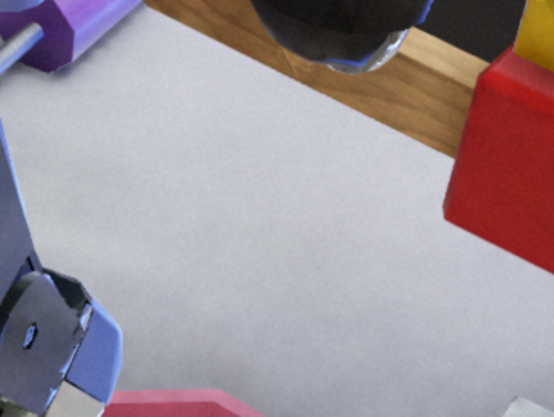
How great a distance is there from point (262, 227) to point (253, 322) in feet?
0.097

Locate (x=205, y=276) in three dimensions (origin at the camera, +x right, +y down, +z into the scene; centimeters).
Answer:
(-1.4, 1.3, 48.6)

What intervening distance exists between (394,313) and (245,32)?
0.329ft

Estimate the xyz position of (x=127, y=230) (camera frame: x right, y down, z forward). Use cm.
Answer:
(-3.0, 0.4, 49.4)

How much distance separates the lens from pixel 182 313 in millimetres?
477

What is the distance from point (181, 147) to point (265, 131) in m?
0.020

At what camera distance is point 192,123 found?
0.525 m

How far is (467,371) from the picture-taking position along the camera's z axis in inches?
18.66

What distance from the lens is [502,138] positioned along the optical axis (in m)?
0.376

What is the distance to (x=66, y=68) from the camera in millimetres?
535

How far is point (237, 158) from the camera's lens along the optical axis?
51.8 centimetres

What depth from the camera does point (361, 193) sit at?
0.514 m

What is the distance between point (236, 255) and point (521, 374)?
61 millimetres

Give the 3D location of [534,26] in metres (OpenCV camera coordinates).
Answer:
(0.038, -0.027, 0.373)

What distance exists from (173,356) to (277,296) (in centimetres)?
2.8

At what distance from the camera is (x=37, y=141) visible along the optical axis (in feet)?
1.685

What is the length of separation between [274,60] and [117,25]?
155 mm

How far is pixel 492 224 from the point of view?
1.260ft
